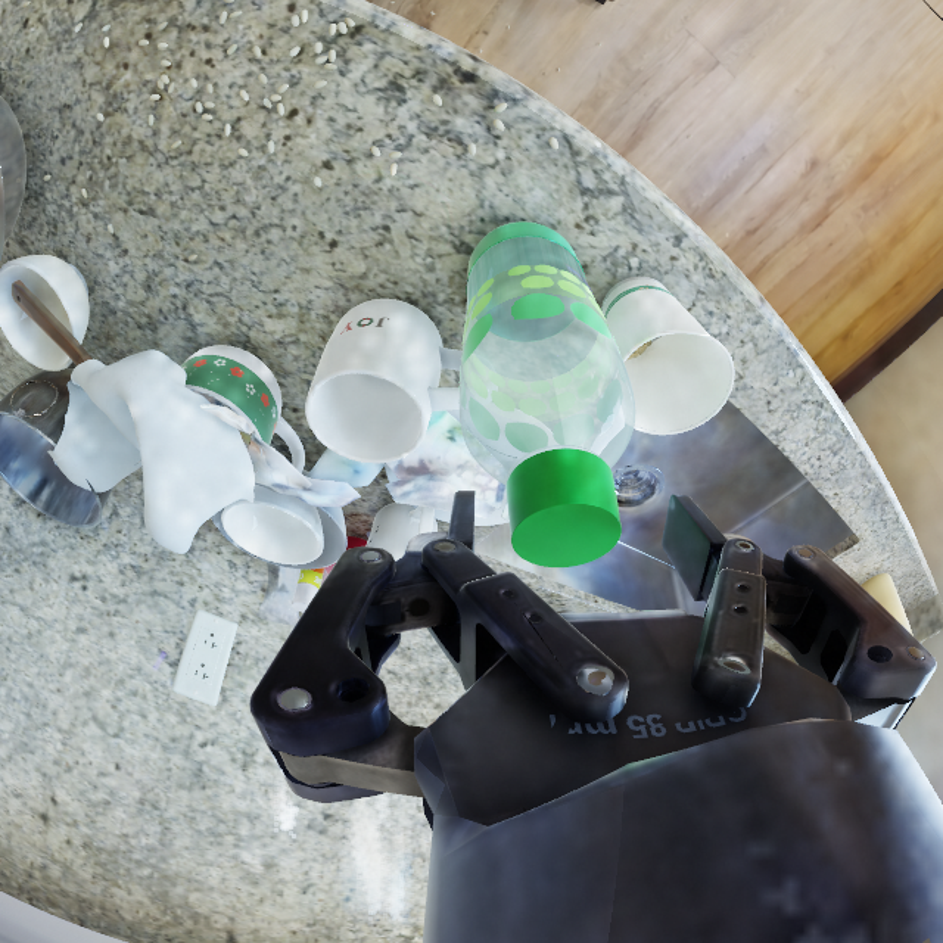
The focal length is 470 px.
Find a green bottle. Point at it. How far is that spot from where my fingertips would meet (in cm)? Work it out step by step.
Where the fingertips would meet: at (571, 507), depth ≈ 16.9 cm
Green bottle: at (537, 401), depth ≈ 17.9 cm
Forward = object depth - fingertip depth = 17.9 - 16.9 = 1.0 cm
Right of the fingertips ≈ -1.1 cm
Down from the fingertips ≈ -4.0 cm
Distance = √(forward² + right² + down²) = √(1.0² + (-1.1)² + (-4.0)²) = 4.3 cm
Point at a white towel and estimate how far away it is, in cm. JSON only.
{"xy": [186, 454], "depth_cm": 30.9}
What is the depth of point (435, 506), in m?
0.479
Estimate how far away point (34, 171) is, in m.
0.235
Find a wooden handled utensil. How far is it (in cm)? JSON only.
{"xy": [55, 332], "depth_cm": 29.8}
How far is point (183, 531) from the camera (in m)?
0.328
